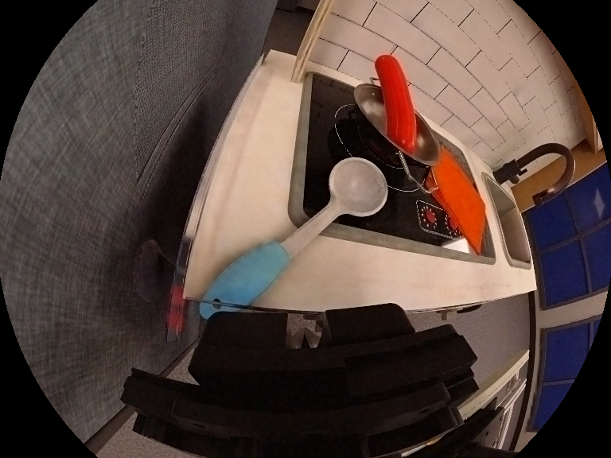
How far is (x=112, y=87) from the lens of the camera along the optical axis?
0.226 feet

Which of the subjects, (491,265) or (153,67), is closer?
(153,67)

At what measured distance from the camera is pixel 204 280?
0.314ft

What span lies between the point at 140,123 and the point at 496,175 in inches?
22.86

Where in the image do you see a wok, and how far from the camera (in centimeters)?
(374,115), 18.6 centimeters

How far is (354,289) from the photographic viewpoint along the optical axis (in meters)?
0.122

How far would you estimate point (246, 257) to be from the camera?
0.098m

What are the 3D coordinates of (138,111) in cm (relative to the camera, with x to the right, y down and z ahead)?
(-12.7, -9.0, 11.0)

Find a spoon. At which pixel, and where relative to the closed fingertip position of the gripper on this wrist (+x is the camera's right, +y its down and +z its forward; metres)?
[360,199], offset (0.038, -0.097, -0.012)

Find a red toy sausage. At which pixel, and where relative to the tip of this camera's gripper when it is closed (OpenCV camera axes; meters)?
(404, 125), offset (0.083, -0.162, 0.000)

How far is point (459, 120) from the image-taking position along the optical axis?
25.7 cm

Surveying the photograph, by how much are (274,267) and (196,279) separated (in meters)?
0.040

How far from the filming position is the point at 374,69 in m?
0.214

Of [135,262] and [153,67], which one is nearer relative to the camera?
[153,67]

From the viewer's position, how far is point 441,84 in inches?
8.24

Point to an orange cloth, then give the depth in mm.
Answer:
(450, 190), 190 mm

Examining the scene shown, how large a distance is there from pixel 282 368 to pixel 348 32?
0.963 ft

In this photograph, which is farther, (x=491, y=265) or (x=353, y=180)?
(x=491, y=265)

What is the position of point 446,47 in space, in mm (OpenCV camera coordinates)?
(177, -228, 154)

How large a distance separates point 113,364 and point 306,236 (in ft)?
0.646

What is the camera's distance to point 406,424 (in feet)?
0.090
